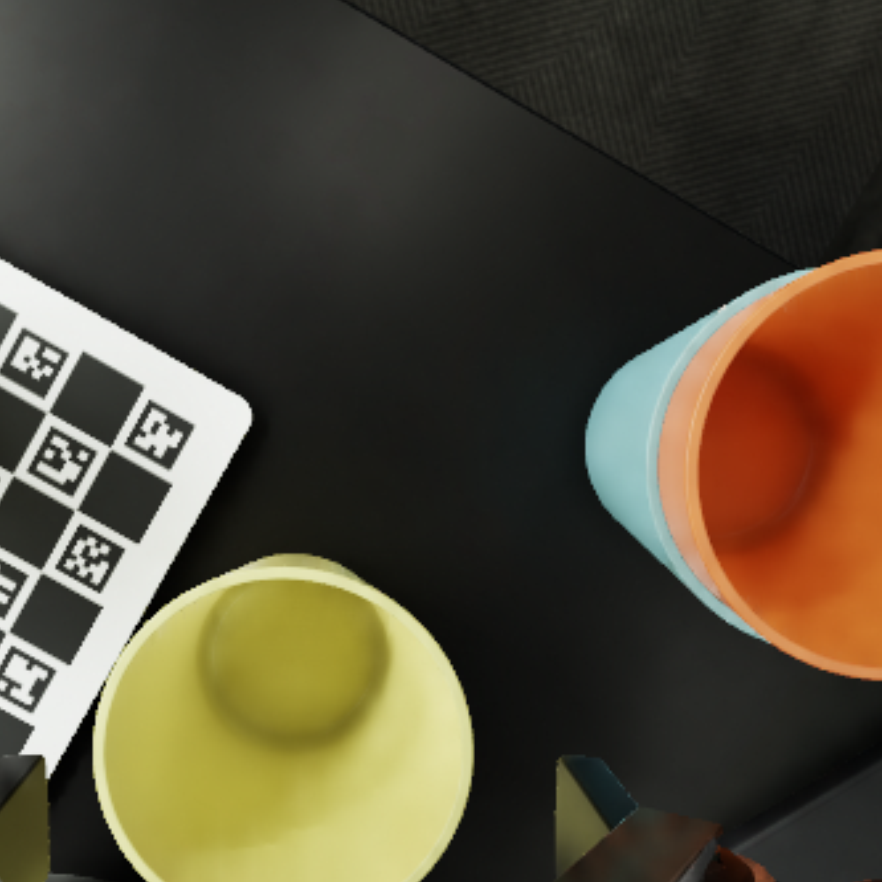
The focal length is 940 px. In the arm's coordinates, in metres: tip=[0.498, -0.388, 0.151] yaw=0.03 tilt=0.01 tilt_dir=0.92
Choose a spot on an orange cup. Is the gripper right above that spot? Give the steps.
Orange cup: pixel (854, 456)
Where the gripper would land: (307, 642)
Gap right in the image ≈ 0.136 m
Gap up in the image ≈ 0.054 m
Image right, in the arm's axes = (cos(yaw), sin(yaw)) = (cos(0.03), sin(0.03)) = (1.000, 0.030)
Image up, in the arm's axes = (-sin(yaw), cos(yaw)) = (-0.030, 1.000)
Move = gap right × image right + gap up × image up = 0.136 × (1.000, 0.030) + 0.054 × (-0.030, 1.000) = (0.134, 0.058) m
New position = tip + move = (0.498, -0.388) + (0.134, 0.058) = (0.632, -0.330) m
Length of the move = √(0.134² + 0.058²) = 0.146 m
Lined up (within 0.02 m)? 0.146 ≥ 0.02, so no
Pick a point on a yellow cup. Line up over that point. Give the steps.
Yellow cup: pixel (263, 708)
Where the gripper would land: (307, 642)
Gap right in the image ≈ -0.014 m
Gap up in the image ≈ -0.020 m
Image right, in the arm's axes = (cos(yaw), sin(yaw)) = (cos(0.03), sin(0.03)) = (1.000, 0.030)
Image up, in the arm's axes = (-sin(yaw), cos(yaw)) = (-0.030, 1.000)
Move = gap right × image right + gap up × image up = -0.014 × (1.000, 0.030) + (-0.020) × (-0.030, 1.000) = (-0.013, -0.020) m
New position = tip + move = (0.498, -0.388) + (-0.013, -0.020) = (0.485, -0.408) m
Length of the move = √((-0.013)² + (-0.020)²) = 0.024 m
Already lined up (within 0.02 m)? 0.024 ≥ 0.02, so no
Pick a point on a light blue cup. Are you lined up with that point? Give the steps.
Light blue cup: pixel (634, 475)
Where the gripper would land: (307, 642)
Gap right in the image ≈ 0.070 m
Gap up in the image ≈ 0.052 m
Image right, in the arm's axes = (cos(yaw), sin(yaw)) = (cos(0.03), sin(0.03)) = (1.000, 0.030)
Image up, in the arm's axes = (-sin(yaw), cos(yaw)) = (-0.030, 1.000)
Move = gap right × image right + gap up × image up = 0.070 × (1.000, 0.030) + 0.052 × (-0.030, 1.000) = (0.068, 0.054) m
New position = tip + move = (0.498, -0.388) + (0.068, 0.054) = (0.566, -0.334) m
Length of the move = √(0.068² + 0.054²) = 0.087 m
Lined up (within 0.02 m)? 0.087 ≥ 0.02, so no
